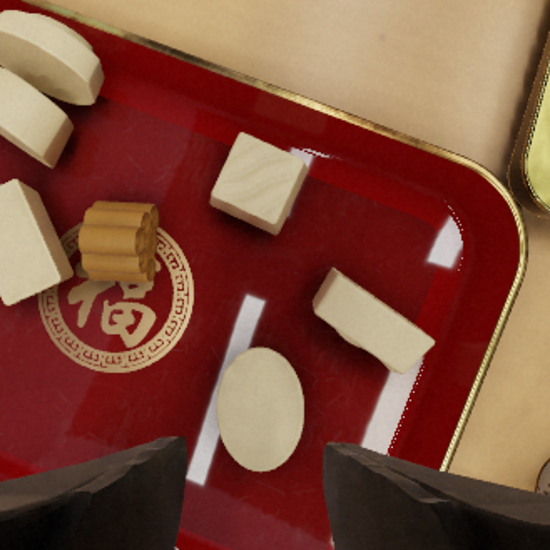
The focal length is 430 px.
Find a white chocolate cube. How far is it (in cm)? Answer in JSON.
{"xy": [269, 178], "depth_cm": 13.4}
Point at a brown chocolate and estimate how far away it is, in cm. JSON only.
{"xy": [122, 226], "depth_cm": 13.4}
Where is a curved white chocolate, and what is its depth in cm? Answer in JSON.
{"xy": [40, 37], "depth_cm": 12.7}
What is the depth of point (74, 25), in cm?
13.7
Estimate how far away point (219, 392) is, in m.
0.134
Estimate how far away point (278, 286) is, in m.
0.148
